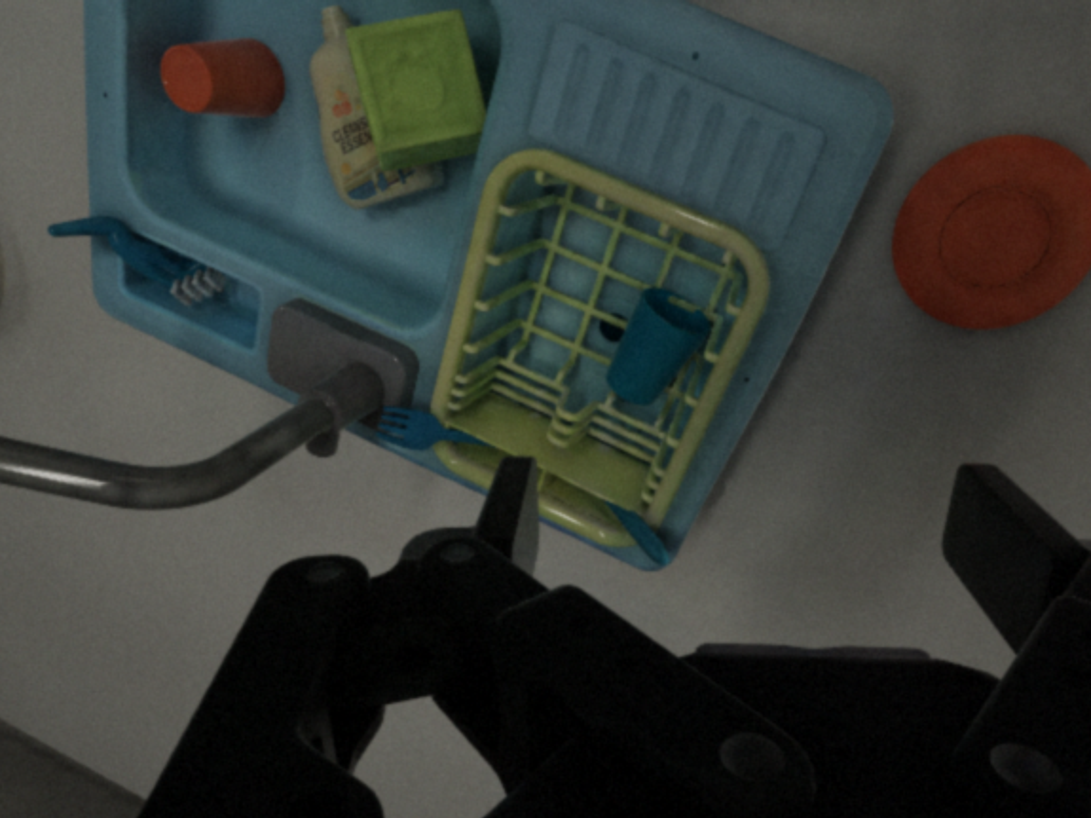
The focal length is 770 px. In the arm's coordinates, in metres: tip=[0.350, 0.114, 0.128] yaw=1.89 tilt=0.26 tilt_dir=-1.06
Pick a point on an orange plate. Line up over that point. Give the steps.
Orange plate: at (1012, 211)
Going straight down, the gripper lands at: (789, 276)
Offset right in the picture ≈ 0.100 m
Offset up in the picture ≈ 0.019 m
Picture right, in the arm's axes = (cos(yaw), sin(yaw)) = (cos(1.89), sin(1.89)) = (-0.314, 0.949)
Picture up, in the arm's axes = (-sin(yaw), cos(yaw)) = (-0.949, -0.314)
Move = offset right × picture right + offset up × picture up = 0.100 × (-0.314, 0.949) + 0.019 × (-0.949, -0.314) = (-0.049, 0.089) m
Target = tip + move = (0.350, 0.114) + (-0.049, 0.089) = (0.301, 0.203) m
Distance to move = √((-0.049)² + 0.089²) = 0.102 m
Already lined up (within 0.02 m)? 0.102 ≥ 0.02, so no
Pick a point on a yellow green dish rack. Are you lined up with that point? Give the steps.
Yellow green dish rack: at (560, 467)
Going straight down, the gripper lands at: (789, 276)
Offset right in the picture ≈ -0.109 m
Offset up in the picture ≈ -0.113 m
Picture right, in the arm's axes = (cos(yaw), sin(yaw)) = (cos(1.89), sin(1.89)) = (-0.314, 0.949)
Picture up, in the arm's axes = (-sin(yaw), cos(yaw)) = (-0.949, -0.314)
Move = offset right × picture right + offset up × picture up = -0.109 × (-0.314, 0.949) + (-0.113) × (-0.949, -0.314) = (0.141, -0.068) m
Target = tip + move = (0.350, 0.114) + (0.141, -0.068) = (0.491, 0.046) m
Distance to move = √(0.141² + (-0.068)²) = 0.157 m
Lined up (within 0.02 m)? 0.157 ≥ 0.02, so no
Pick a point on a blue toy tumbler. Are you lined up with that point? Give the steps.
Blue toy tumbler: at (628, 372)
Going straight down, the gripper lands at: (789, 276)
Offset right in the picture ≈ -0.077 m
Offset up in the picture ≈ -0.061 m
Picture right, in the arm's axes = (cos(yaw), sin(yaw)) = (cos(1.89), sin(1.89)) = (-0.314, 0.949)
Picture up, in the arm's axes = (-sin(yaw), cos(yaw)) = (-0.949, -0.314)
Move = offset right × picture right + offset up × picture up = -0.077 × (-0.314, 0.949) + (-0.061) × (-0.949, -0.314) = (0.082, -0.054) m
Target = tip + move = (0.350, 0.114) + (0.082, -0.054) = (0.432, 0.060) m
Distance to move = √(0.082² + (-0.054)²) = 0.098 m
Lined up (within 0.02 m)? 0.098 ≥ 0.02, so no
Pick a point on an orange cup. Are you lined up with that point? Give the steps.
Orange cup: at (234, 65)
Going straight down, the gripper lands at: (789, 276)
Offset right in the picture ≈ -0.296 m
Offset up in the picture ≈ 0.084 m
Picture right, in the arm's axes = (cos(yaw), sin(yaw)) = (cos(1.89), sin(1.89)) = (-0.314, 0.949)
Picture up, in the arm's axes = (-sin(yaw), cos(yaw)) = (-0.949, -0.314)
Move = offset right × picture right + offset up × picture up = -0.296 × (-0.314, 0.949) + 0.084 × (-0.949, -0.314) = (0.013, -0.307) m
Target = tip + move = (0.350, 0.114) + (0.013, -0.307) = (0.363, -0.193) m
Distance to move = √(0.013² + (-0.307)²) = 0.307 m
Lined up (within 0.02 m)? 0.307 ≥ 0.02, so no
